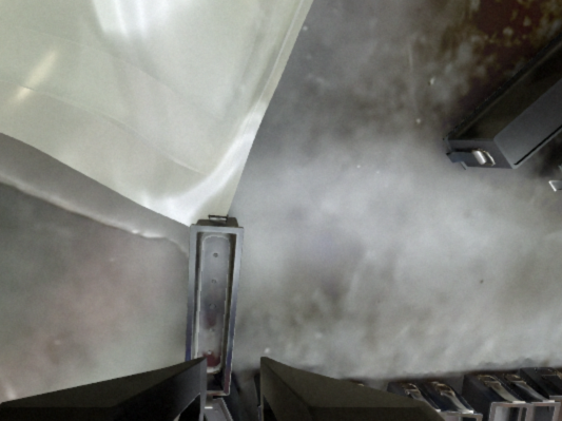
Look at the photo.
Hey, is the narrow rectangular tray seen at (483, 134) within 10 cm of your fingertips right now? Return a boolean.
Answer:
false
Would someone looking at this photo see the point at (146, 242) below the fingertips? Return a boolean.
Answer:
false
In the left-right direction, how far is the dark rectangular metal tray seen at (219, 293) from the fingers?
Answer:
1.3 cm to the left
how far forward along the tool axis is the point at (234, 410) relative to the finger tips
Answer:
approximately 11.8 cm
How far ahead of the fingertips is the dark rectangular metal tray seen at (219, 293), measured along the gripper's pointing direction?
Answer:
approximately 8.0 cm
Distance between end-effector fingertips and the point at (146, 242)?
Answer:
approximately 12.6 cm
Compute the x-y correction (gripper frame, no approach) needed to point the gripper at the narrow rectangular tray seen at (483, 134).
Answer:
15.3 cm to the right and 11.5 cm up
